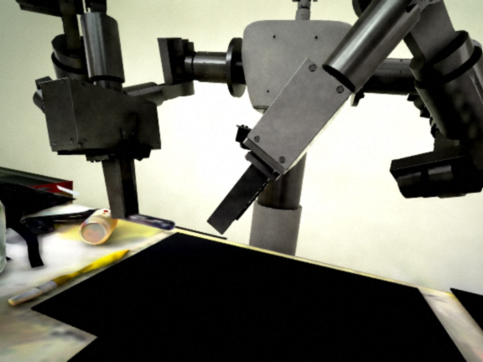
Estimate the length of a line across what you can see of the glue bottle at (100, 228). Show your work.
Physical size ≈ 6.1 cm
Endpoints: (89, 217), (108, 237)
Apparent size = √((108 - 89)² + (237 - 217)²) = 28 px
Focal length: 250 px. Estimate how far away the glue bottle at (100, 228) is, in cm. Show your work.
Distance from the camera = focal length × physical size / apparent size = 250 × 6.1 / 28 = 54.5 cm
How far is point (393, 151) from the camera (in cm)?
162.7
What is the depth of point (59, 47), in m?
0.398
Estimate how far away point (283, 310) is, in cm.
42.2
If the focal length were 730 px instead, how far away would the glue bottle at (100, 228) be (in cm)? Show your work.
Distance from the camera = focal length × physical size / apparent size = 730 × 6.1 / 28 = 159.0 cm
